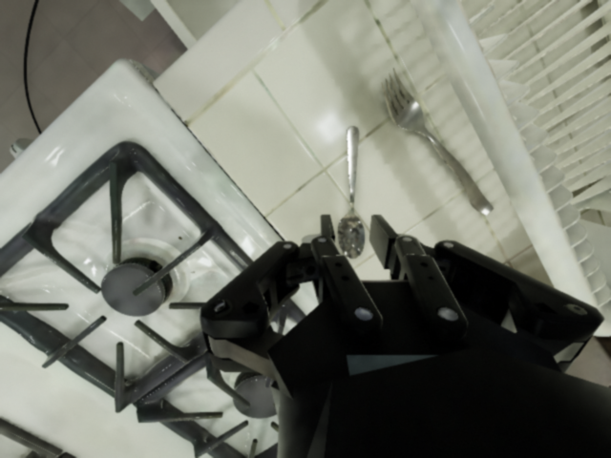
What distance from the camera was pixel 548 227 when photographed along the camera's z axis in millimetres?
147

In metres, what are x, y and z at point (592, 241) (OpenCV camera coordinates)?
(0.261, 0.012, 0.215)

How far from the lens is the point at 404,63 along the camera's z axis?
0.218 metres

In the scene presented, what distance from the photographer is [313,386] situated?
2.00 inches

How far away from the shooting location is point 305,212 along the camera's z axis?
253 millimetres

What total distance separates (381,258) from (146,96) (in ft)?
0.797

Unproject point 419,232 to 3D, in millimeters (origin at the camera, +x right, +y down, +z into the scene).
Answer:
(128, 4, 267)

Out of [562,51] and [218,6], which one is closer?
[562,51]

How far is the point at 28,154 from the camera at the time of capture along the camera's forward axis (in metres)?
0.219

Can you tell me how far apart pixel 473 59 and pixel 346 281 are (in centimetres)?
12.8

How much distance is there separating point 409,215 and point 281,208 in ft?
0.459

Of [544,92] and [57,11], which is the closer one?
[544,92]

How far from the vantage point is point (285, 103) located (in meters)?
0.221

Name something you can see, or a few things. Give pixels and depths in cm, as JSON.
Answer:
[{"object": "small silver spoon", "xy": [355, 241], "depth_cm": 25.8}, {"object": "white dish rack", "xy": [572, 243], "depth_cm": 15.6}, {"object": "stove grate", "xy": [121, 161], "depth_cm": 21.0}]

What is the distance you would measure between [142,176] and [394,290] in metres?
0.262

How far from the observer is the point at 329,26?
20.6cm

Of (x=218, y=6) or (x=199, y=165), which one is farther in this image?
(x=218, y=6)

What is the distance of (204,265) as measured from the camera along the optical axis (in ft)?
0.981
